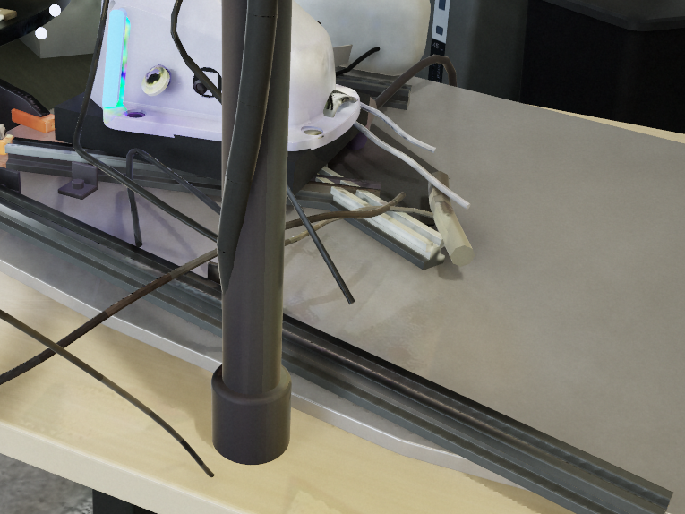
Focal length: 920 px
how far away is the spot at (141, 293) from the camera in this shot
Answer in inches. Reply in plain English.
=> The spot at (141, 293) sits about 19.3 inches away.
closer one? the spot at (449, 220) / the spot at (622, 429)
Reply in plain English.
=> It's the spot at (622, 429).
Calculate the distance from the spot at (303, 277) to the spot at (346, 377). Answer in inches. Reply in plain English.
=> ~4.8 inches
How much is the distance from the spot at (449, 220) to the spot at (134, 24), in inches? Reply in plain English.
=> Close to 10.5 inches.
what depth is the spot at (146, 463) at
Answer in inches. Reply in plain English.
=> Roughly 17.7 inches.
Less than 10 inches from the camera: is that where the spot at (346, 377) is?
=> No.
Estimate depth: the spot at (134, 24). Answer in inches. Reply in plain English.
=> Its depth is about 25.7 inches.
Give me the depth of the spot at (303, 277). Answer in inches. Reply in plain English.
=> That's 23.6 inches.
